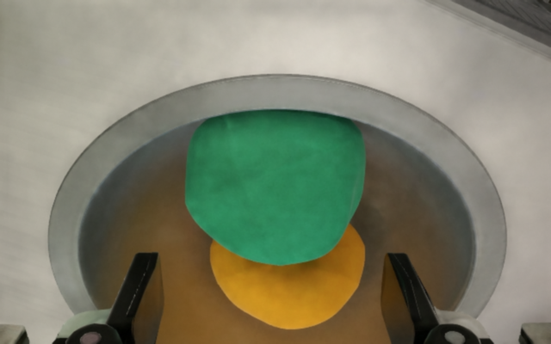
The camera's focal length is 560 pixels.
> What's the offset between my fingertips and the point at (516, 218), per axis of my own frame (cm)? Count right and up and forward as positive.
[8.4, 0.8, 1.6]
> how much further forward from fingertips to the point at (492, 122)
Measure in cm.
0.7
> How far away along the pointing direction is the point at (58, 204) from the gripper fingertips (cm)?
1.3
> Which horizontal and vertical shift centers the end effector on the point at (492, 122) (cm)? Use signs: + is right and up.
[6.7, 4.5]
